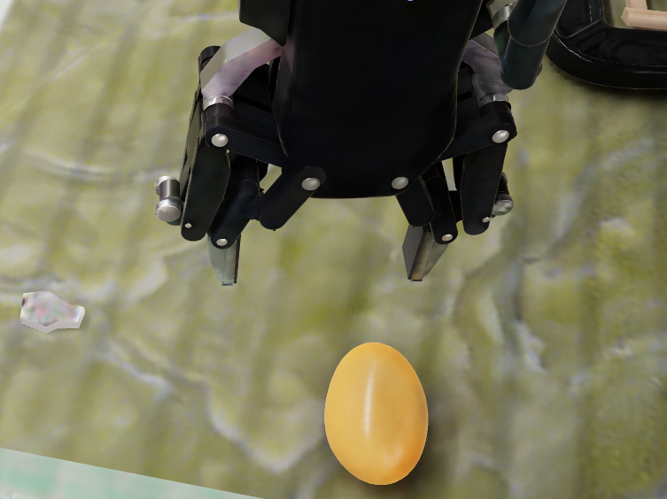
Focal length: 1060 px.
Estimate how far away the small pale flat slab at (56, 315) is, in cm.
53.9
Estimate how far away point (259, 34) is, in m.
0.35
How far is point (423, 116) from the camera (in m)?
0.36
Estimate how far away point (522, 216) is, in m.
0.59
